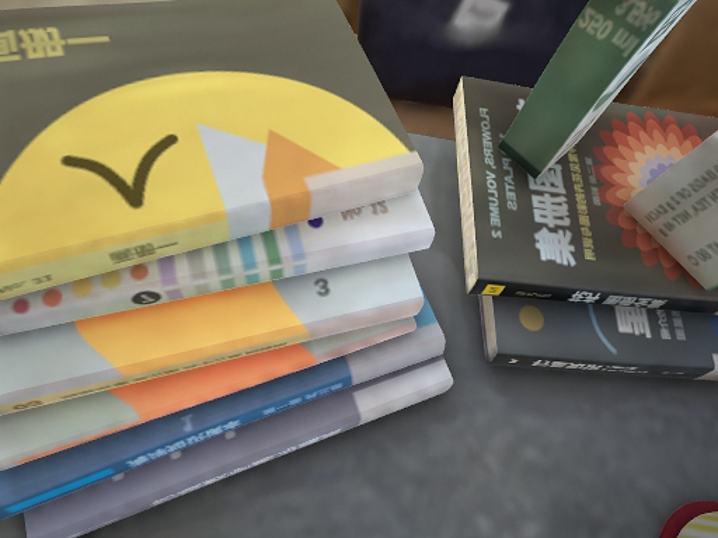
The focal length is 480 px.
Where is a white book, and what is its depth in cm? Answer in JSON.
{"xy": [356, 236], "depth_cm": 24.5}
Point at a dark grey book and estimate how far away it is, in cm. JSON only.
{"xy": [602, 350], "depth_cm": 31.2}
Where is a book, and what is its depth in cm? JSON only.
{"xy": [30, 428], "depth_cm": 21.6}
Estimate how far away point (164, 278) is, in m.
0.22
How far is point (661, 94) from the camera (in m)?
0.88
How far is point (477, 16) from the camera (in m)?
0.70
